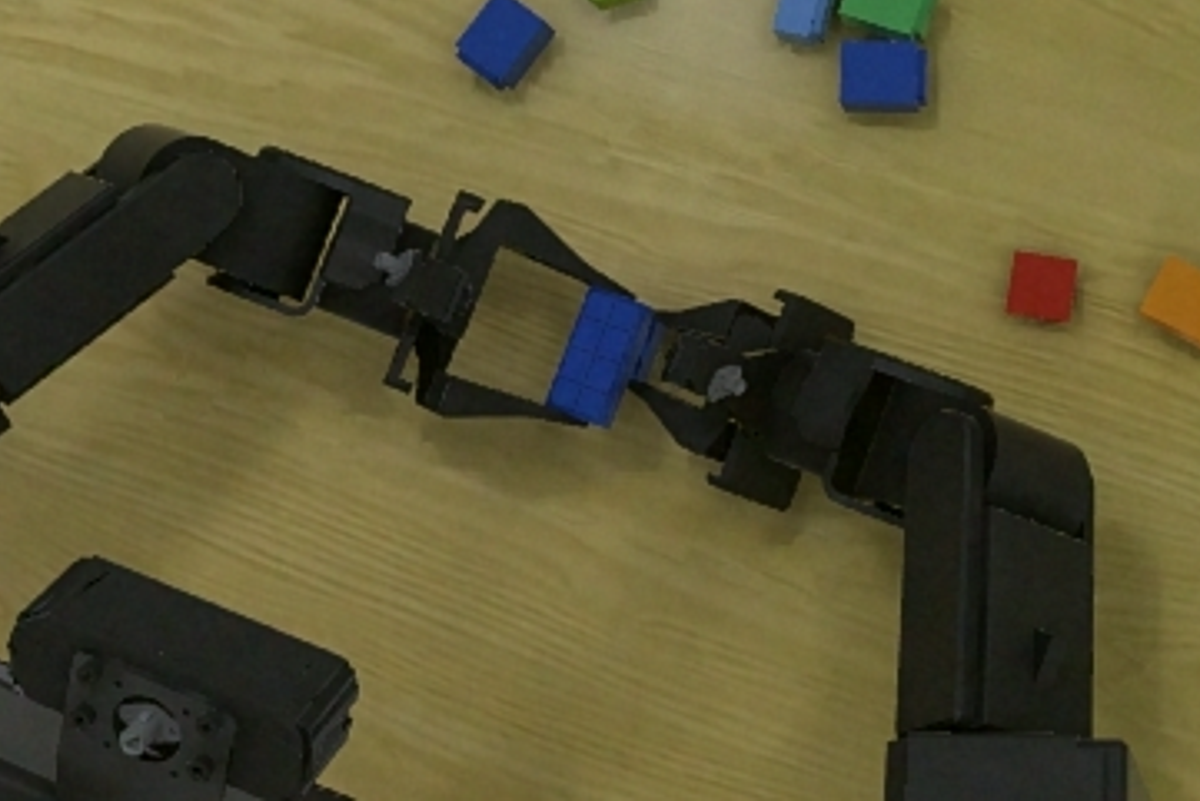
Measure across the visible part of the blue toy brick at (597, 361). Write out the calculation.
True size: about 6.4 cm
Endpoints: (576, 418), (623, 296)
Apparent size = sqrt((623 - 576)^2 + (418 - 296)^2) = 131 px
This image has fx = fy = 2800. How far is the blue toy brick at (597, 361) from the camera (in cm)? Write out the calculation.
Depth = focal length * true size / apparent size = 2800 * 6.4 / 131 = 136.8 cm
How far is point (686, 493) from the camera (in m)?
1.435
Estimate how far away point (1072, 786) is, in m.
1.154
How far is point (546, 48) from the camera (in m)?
1.490
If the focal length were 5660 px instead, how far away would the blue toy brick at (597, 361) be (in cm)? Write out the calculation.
Depth = focal length * true size / apparent size = 5660 * 6.4 / 131 = 276.5 cm
